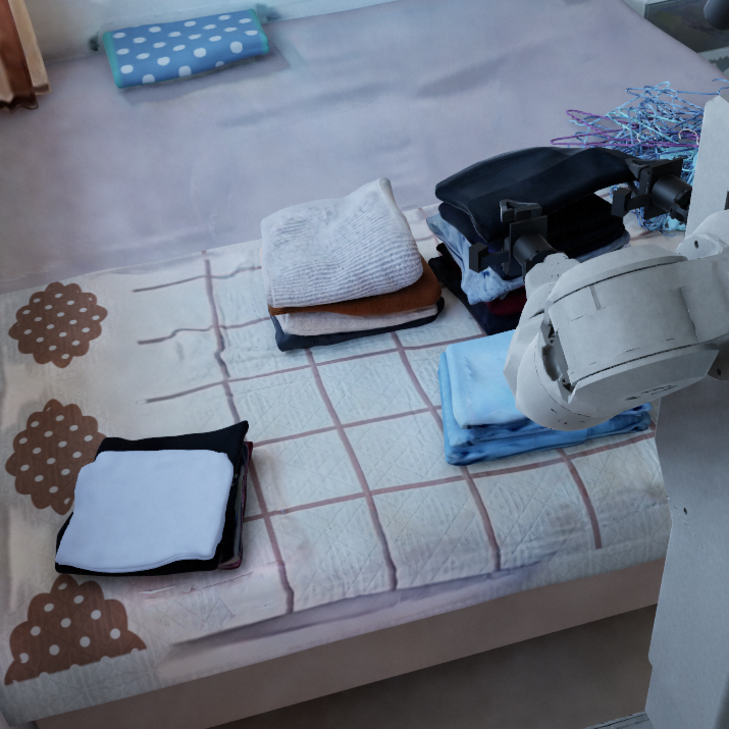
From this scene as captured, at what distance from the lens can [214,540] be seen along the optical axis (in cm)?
159.2

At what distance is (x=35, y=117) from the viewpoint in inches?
111.36

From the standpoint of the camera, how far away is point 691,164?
234.3cm

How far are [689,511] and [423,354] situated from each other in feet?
2.874

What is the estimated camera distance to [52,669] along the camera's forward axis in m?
1.562

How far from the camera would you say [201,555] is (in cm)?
158.0

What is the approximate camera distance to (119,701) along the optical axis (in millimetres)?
1774

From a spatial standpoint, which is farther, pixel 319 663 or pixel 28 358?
pixel 28 358

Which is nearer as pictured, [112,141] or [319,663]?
[319,663]

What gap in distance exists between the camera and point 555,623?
6.520 ft

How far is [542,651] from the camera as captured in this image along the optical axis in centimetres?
210.0

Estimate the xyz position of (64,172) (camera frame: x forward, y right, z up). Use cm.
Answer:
(259.9, -73.4, 47.0)

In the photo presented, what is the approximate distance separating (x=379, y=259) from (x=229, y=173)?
74.7 centimetres

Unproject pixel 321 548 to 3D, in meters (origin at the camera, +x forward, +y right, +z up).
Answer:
(1.664, -0.067, -0.283)

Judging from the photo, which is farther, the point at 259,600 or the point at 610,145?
the point at 610,145

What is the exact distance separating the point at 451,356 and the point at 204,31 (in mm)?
1564

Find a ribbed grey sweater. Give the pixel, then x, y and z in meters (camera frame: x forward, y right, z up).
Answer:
(348, 263), at (1.957, -0.030, 0.184)

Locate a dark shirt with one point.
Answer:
(233, 523)

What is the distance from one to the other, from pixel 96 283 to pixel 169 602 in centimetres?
85.5
